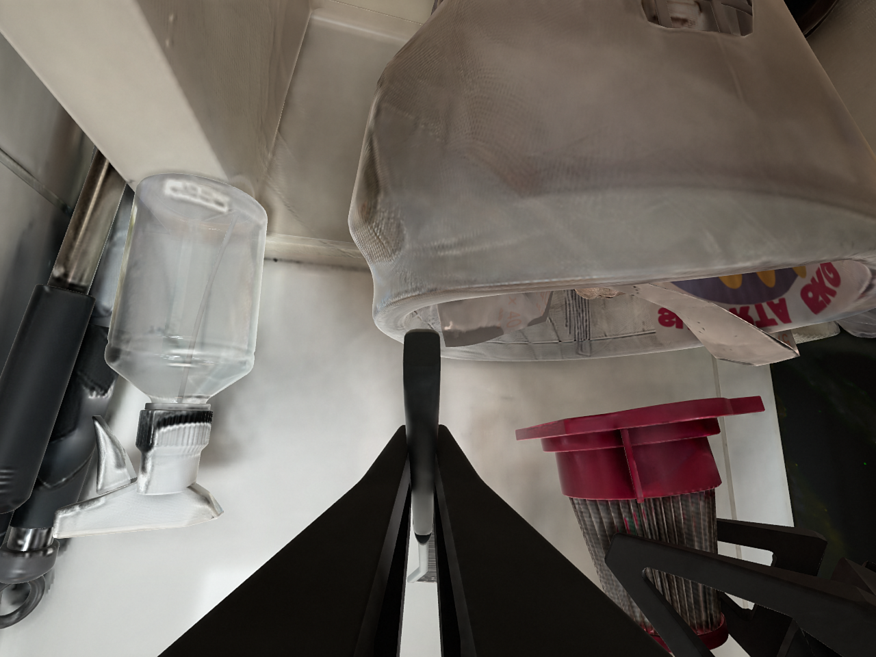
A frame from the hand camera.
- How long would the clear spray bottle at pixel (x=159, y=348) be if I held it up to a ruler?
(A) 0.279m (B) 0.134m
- B
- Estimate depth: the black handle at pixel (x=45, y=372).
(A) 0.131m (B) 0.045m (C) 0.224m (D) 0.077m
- C
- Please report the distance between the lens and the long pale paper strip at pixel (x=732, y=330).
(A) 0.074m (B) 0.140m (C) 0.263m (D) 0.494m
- C
